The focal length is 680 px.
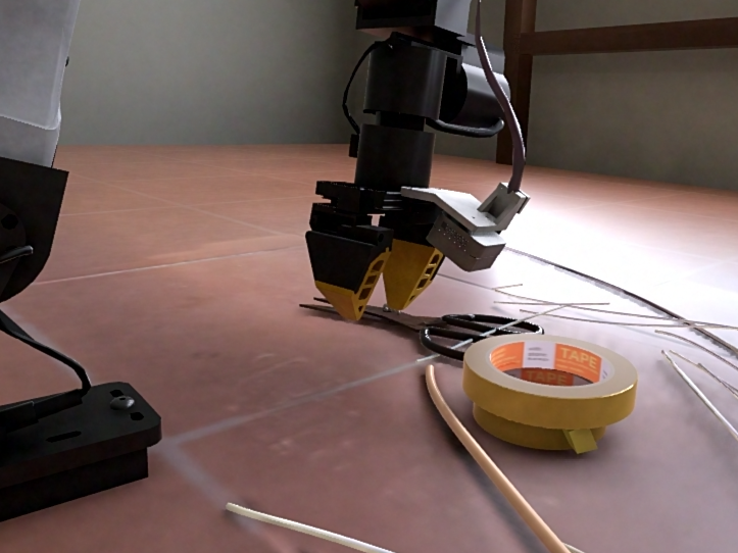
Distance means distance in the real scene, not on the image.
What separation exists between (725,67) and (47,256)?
6.204 feet

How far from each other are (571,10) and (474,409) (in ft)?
6.666

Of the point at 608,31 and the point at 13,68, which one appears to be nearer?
the point at 13,68

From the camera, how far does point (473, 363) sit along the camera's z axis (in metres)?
0.419

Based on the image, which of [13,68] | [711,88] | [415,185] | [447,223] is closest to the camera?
[13,68]

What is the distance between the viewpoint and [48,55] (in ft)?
1.012

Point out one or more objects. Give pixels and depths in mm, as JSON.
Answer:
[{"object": "beige cane", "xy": [435, 394], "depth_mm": 439}, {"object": "yellow tape roll", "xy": [615, 397], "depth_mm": 379}, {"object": "black handled scissors", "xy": [390, 314], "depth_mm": 612}]

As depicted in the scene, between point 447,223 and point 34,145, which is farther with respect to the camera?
point 447,223

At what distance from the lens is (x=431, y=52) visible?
18.46 inches

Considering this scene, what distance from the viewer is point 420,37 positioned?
1.649 feet

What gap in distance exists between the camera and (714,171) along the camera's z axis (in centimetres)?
180.8

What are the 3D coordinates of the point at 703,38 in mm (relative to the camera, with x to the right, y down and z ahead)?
(894, -635, 1710)

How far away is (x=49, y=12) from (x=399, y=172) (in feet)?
0.802

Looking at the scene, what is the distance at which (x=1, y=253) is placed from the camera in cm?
29.6

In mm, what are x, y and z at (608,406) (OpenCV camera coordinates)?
(136, 74, 378)

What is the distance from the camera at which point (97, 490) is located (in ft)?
1.155

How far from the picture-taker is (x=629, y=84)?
198.8 centimetres

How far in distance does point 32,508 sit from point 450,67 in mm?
387
